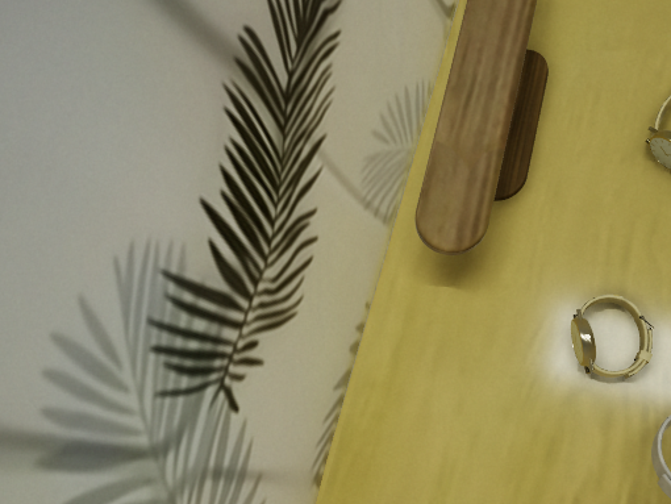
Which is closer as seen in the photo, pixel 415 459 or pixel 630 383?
pixel 630 383

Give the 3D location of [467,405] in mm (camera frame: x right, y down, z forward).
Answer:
(94, 109, 486)

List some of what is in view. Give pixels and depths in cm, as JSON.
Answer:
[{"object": "brown wooden watch stand", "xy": [482, 175], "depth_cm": 46.7}, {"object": "light strap watch", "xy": [578, 329], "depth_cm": 44.2}]

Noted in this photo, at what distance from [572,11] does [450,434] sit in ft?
1.147

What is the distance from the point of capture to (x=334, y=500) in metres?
0.505

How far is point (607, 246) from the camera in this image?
1.577 ft

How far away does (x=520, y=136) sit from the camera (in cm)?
52.8

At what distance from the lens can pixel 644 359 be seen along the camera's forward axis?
0.436 meters

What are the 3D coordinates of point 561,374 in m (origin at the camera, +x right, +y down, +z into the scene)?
(0.154, 0.083, 0.467)

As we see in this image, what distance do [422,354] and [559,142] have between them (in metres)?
0.192

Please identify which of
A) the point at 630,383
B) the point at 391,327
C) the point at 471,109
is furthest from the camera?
the point at 391,327

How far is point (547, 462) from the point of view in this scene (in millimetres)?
453

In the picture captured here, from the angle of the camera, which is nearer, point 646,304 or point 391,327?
point 646,304

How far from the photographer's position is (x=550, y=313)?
1.582 ft

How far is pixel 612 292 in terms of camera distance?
0.469 meters

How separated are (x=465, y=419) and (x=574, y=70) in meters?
0.282

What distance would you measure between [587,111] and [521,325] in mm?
173

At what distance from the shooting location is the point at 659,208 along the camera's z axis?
0.474 meters
